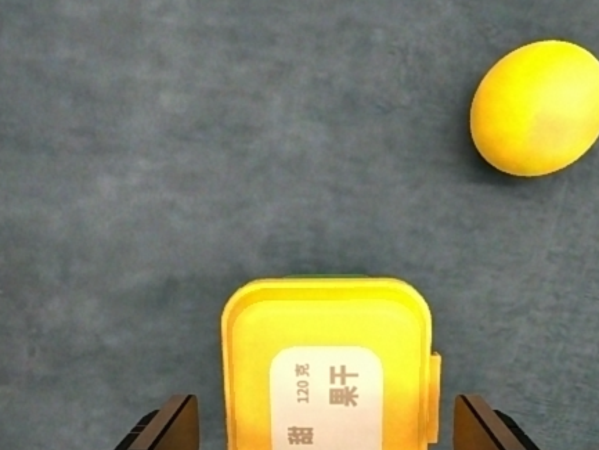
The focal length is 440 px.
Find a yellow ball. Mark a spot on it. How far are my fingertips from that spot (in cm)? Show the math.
Where the fingertips would meet: pixel (325, 413), depth ≈ 15.1 cm
Yellow ball: pixel (522, 94), depth ≈ 15.6 cm
Ahead = object depth - fingertip depth = 15.6 - 15.1 = 0.5 cm
Right of the fingertips ≈ 7.1 cm
Down from the fingertips ≈ -11.3 cm
Straight-line distance = √(ahead² + right² + down²) = √(0.5² + 7.1² + (-11.3)²) = 13.4 cm
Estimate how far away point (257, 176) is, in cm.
20.8
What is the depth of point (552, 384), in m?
0.223
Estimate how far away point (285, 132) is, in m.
0.204
